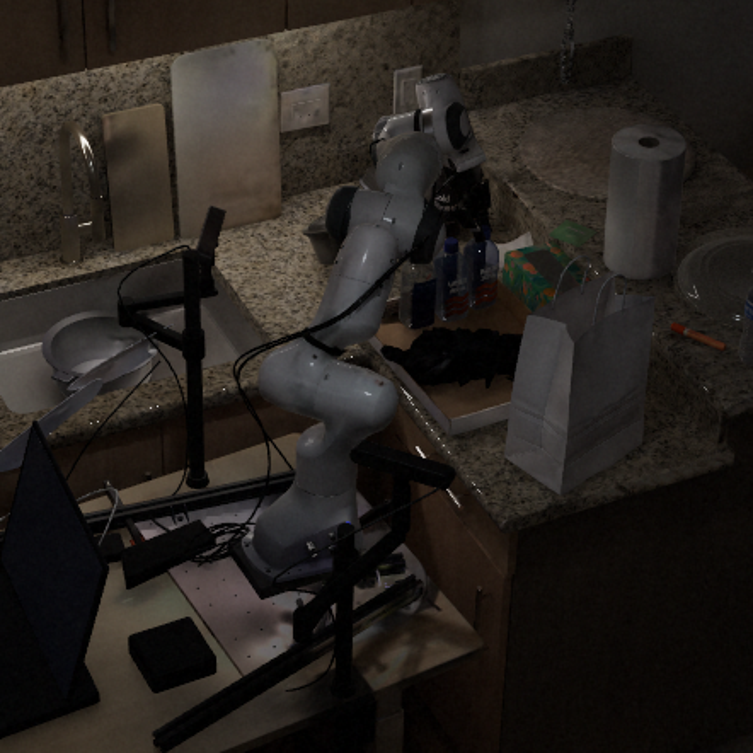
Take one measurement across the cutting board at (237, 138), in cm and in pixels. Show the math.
True span ~ 23.7 cm
Opposite edges: (173, 142), (279, 136)
Span in pixels = sqrt((279 - 173)**2 + (142 - 136)**2) = 106 px
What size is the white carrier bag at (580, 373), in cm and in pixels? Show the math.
True span ~ 39.2 cm
Opposite edges: (568, 492), (591, 281)
Span in pixels = sqrt((591 - 568)**2 + (492 - 281)**2) = 212 px
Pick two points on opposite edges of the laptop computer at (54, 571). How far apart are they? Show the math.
True span ~ 43.6 cm
Opposite edges: (54, 458), (54, 718)
Span in pixels = 718 - 458 = 260 px
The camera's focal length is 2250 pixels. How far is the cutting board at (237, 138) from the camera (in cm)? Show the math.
Depth = focal length * true span / span in pixels = 2250 * 23.7 / 106 = 503.1 cm
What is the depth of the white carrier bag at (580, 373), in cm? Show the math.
Depth = focal length * true span / span in pixels = 2250 * 39.2 / 212 = 416.0 cm
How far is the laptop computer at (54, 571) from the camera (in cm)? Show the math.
Depth = focal length * true span / span in pixels = 2250 * 43.6 / 260 = 377.3 cm
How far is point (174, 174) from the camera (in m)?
4.801
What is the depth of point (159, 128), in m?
4.695
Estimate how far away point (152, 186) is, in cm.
474.0
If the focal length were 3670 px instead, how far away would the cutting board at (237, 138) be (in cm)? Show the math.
Depth = focal length * true span / span in pixels = 3670 * 23.7 / 106 = 820.6 cm
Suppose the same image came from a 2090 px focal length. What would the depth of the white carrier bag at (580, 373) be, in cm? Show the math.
Depth = focal length * true span / span in pixels = 2090 * 39.2 / 212 = 386.5 cm
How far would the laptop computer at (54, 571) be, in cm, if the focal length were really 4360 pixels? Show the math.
Depth = focal length * true span / span in pixels = 4360 * 43.6 / 260 = 731.1 cm
